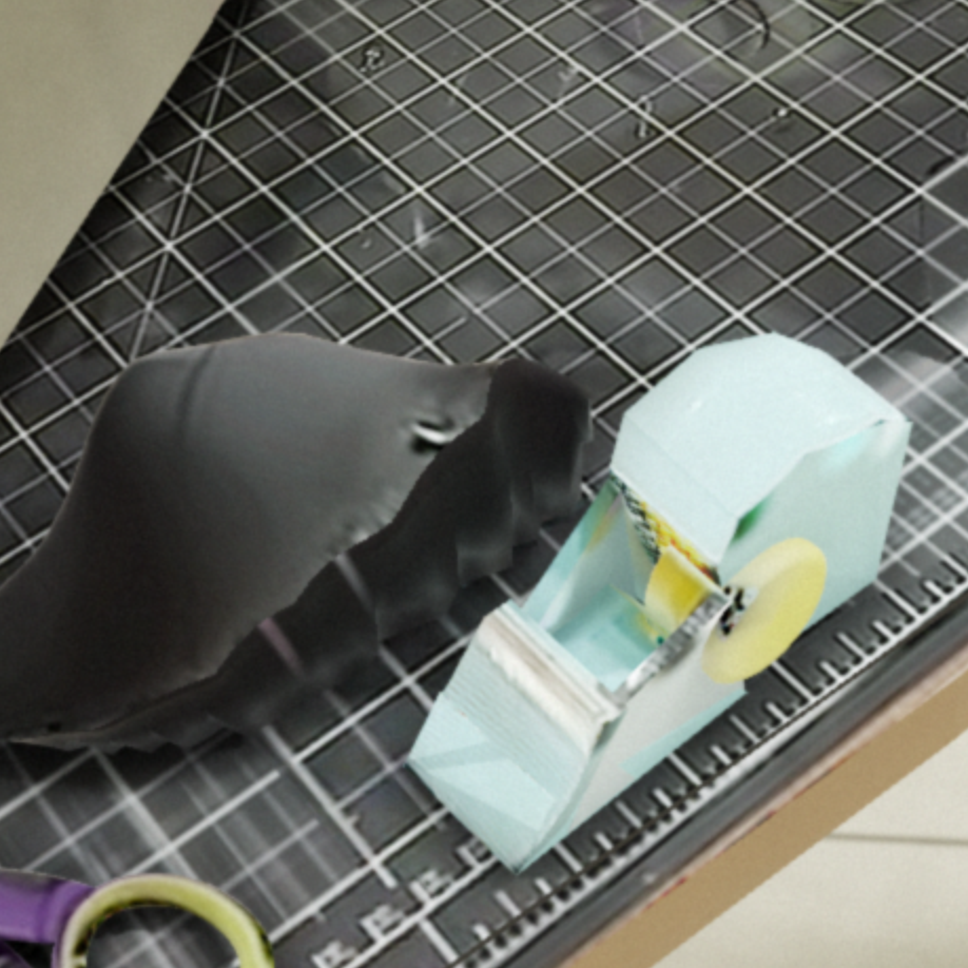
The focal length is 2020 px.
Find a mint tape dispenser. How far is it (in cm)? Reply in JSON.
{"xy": [722, 553], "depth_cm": 31.1}
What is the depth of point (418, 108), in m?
0.459
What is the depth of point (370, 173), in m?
0.447
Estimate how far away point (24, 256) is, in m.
0.410
